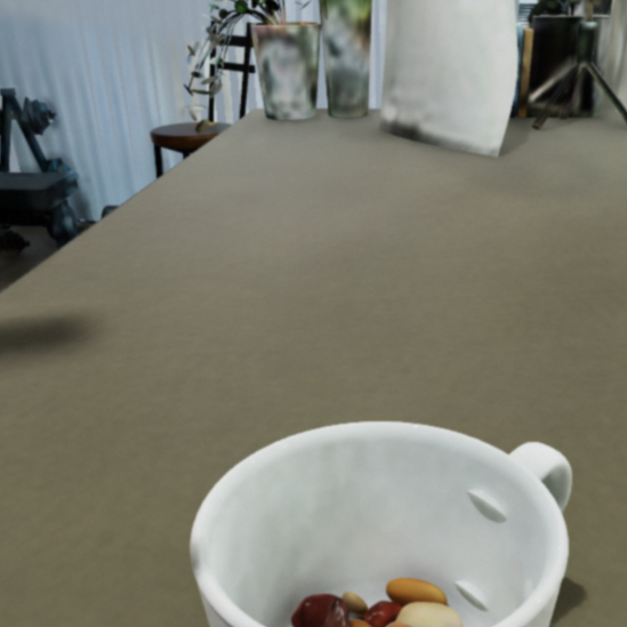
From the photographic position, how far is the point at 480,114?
94.2 cm

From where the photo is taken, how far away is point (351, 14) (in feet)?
3.756

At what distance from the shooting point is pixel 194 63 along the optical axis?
48.53 inches

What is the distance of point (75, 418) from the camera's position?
1.220 ft

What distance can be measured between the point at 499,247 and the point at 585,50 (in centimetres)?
61.3

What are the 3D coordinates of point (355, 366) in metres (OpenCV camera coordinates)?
(0.024, 0.030, 0.411)

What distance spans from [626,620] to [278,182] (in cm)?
66.1

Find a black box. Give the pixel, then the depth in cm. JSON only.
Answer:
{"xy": [562, 37], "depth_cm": 112.7}

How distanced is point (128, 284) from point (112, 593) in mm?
319

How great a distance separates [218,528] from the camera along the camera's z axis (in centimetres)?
18.1

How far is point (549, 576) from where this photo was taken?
0.149 meters

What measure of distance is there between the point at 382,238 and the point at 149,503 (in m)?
0.377

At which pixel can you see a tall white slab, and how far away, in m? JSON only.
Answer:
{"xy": [445, 57], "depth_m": 0.983}

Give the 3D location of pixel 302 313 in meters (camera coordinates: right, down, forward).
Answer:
(-0.007, 0.001, 0.484)

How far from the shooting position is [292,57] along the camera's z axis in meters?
1.155

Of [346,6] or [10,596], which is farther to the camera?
[346,6]

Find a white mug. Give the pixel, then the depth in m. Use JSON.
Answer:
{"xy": [421, 480], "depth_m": 0.213}

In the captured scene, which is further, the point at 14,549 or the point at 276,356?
the point at 276,356

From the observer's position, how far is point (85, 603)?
25.2cm
